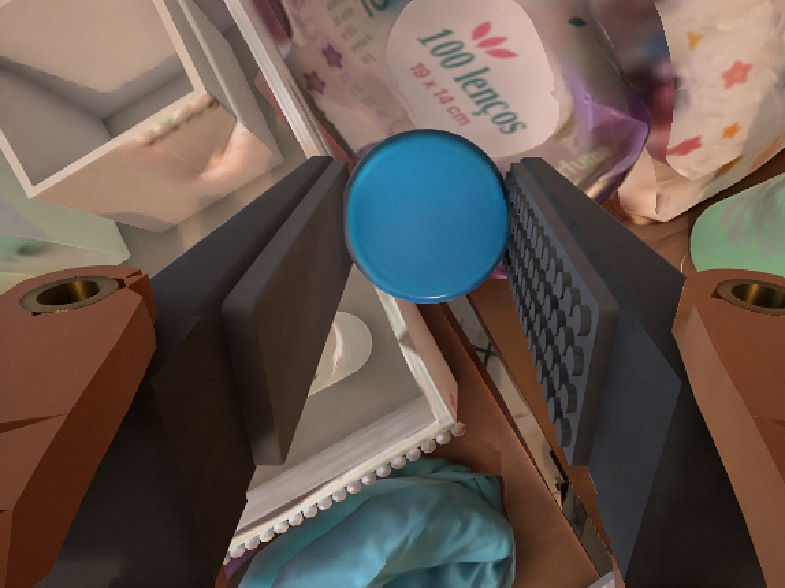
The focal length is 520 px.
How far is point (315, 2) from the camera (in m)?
0.259
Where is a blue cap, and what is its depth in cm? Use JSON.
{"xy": [417, 248], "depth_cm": 9.7}
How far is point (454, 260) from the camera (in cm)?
9.7
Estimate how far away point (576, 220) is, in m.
0.067
